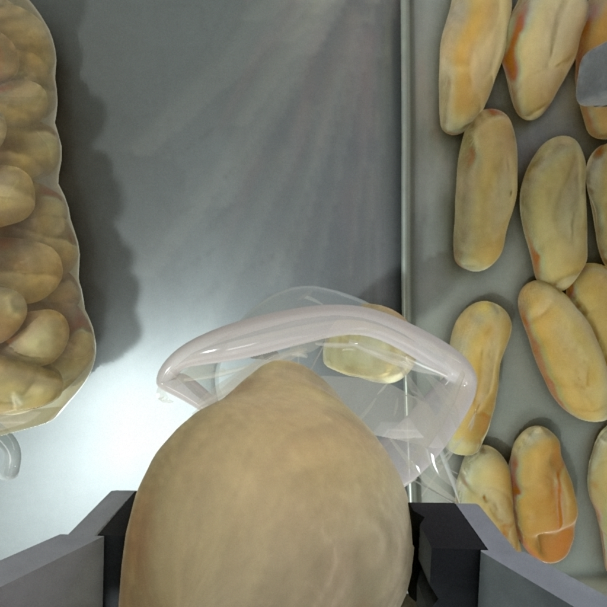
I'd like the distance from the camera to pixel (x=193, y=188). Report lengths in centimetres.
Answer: 40.4
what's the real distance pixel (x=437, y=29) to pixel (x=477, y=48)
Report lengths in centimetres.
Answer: 6.6
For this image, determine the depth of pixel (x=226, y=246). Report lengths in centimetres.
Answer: 40.6
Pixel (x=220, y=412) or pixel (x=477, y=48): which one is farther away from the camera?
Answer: pixel (x=477, y=48)
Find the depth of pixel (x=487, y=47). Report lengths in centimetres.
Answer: 35.2
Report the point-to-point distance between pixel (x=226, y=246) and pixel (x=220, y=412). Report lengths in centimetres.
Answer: 36.0
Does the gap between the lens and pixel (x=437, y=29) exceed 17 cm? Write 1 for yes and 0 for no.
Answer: 1
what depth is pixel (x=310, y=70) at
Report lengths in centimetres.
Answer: 39.8
